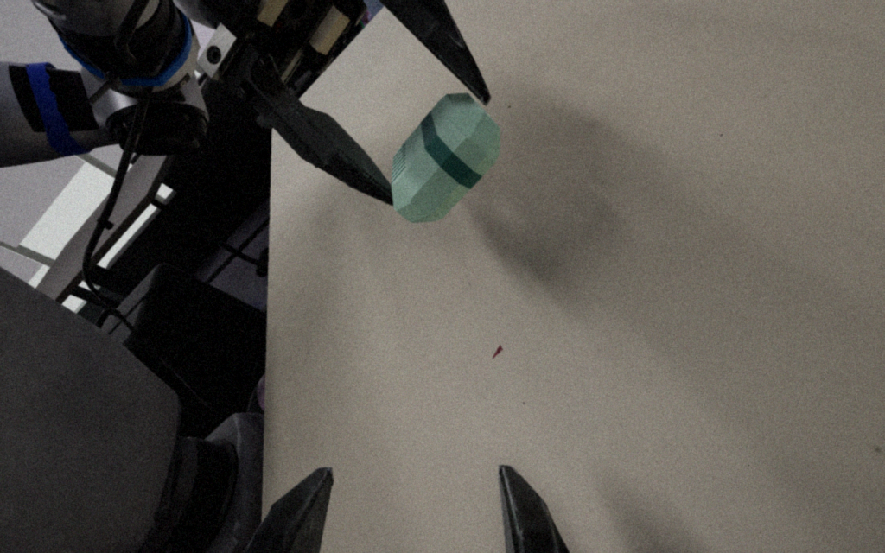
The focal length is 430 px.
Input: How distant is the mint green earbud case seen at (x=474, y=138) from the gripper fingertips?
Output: 10.1 cm
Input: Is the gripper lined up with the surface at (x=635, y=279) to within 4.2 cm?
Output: no
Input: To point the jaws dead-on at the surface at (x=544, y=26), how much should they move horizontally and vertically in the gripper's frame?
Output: right: 8.6 cm, then up: 13.8 cm
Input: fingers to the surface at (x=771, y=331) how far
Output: 12.0 cm
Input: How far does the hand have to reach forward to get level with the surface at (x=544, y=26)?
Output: 29.0 cm
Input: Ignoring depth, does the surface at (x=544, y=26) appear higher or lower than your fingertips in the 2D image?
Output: higher
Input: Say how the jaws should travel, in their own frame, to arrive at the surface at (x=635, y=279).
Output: right: 8.7 cm, then up: 2.4 cm, then forward: 7.4 cm
